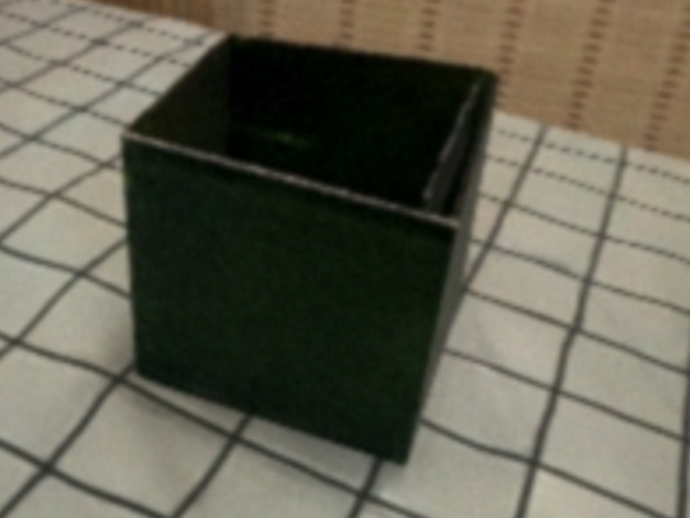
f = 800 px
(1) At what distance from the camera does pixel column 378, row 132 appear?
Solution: 29.9 centimetres
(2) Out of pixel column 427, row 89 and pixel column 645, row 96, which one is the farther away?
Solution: pixel column 645, row 96
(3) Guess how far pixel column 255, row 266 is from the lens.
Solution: 23.8 centimetres
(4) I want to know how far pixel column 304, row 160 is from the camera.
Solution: 31.7 centimetres
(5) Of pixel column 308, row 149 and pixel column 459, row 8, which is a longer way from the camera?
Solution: pixel column 459, row 8
